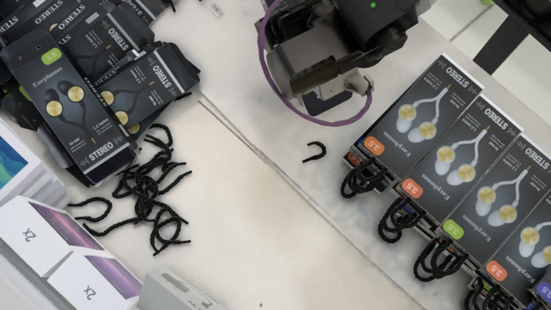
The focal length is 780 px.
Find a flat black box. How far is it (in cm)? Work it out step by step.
Position in the image: (105, 140)
Edges: (22, 36), (120, 172)
Size in the image = sqrt((120 - 22)^2 + (172 - 36)^2) = 168 px
Actual size ≈ 22.3 cm
Depth = focal length * actual size / size in the image = 780 * 22.3 / 168 = 103.5 cm
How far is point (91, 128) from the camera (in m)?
1.039
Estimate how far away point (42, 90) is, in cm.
103.9
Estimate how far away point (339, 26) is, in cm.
81.5
